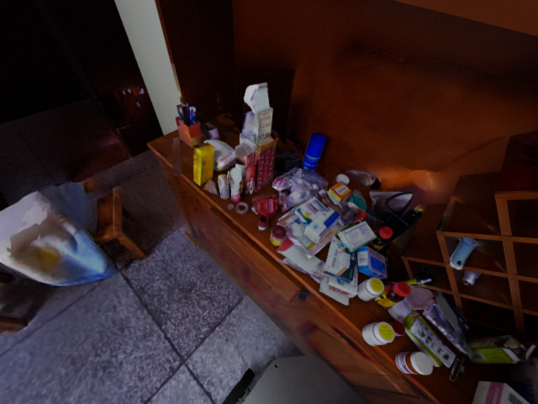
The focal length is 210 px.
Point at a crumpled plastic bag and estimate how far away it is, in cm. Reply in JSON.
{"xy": [296, 193], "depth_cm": 64.0}
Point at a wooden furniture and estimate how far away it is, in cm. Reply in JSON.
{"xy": [276, 270], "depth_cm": 60.8}
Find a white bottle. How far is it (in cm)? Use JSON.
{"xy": [370, 340], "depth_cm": 47.0}
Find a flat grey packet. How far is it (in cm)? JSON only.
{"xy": [440, 301], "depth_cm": 52.9}
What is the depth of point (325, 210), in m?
0.60
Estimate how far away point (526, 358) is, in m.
0.39
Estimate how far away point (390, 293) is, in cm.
49.0
